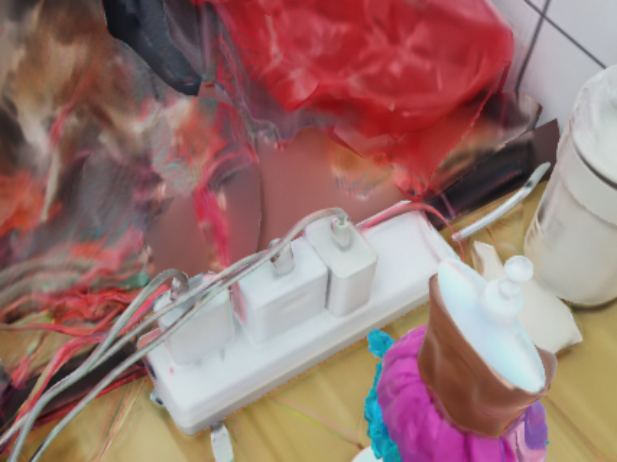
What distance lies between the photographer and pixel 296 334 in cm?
48.4

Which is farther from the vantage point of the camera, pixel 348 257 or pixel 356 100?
pixel 356 100

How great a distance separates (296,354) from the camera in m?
0.477

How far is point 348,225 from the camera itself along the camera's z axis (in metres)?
0.451

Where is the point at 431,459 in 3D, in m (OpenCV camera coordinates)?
(0.051, 0.096, 0.323)

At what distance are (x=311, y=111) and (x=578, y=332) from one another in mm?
249

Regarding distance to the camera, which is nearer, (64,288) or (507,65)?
(64,288)

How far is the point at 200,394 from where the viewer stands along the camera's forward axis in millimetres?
461

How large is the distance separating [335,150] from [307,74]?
6.5 centimetres

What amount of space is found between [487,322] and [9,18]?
545 mm

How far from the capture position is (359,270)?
0.451 meters

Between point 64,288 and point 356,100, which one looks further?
point 356,100

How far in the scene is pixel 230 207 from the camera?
552 millimetres

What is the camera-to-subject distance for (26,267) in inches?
20.74

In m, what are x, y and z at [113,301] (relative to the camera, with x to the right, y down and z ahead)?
(-0.131, 0.047, 0.514)

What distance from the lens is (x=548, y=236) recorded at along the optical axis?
1.661ft

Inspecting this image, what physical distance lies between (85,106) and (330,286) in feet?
0.869
